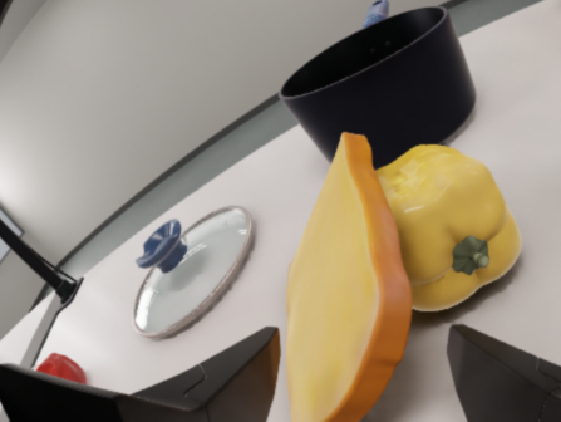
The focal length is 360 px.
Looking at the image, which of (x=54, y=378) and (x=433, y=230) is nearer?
(x=54, y=378)

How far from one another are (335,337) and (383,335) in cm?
3.1

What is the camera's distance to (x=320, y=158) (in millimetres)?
378

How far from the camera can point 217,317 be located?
0.277 metres

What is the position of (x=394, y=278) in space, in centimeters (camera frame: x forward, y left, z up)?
(10.5, -3.5, -2.1)

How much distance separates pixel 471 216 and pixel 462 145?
14.4cm

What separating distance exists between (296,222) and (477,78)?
23.6cm

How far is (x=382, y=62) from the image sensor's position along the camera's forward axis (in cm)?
22.2

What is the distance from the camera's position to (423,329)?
16.2cm

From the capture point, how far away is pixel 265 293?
263mm

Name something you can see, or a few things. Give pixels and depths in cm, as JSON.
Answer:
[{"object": "clear glass lid", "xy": [211, 250], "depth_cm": 32.6}]

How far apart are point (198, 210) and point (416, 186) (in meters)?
0.390

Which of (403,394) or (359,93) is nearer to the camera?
(403,394)

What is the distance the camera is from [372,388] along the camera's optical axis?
0.101 meters

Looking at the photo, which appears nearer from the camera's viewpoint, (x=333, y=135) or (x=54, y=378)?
(x=54, y=378)

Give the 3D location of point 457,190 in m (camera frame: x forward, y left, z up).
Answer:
(0.132, -0.071, 0.009)

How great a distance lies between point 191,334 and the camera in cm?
28.1

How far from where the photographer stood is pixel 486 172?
0.132 meters
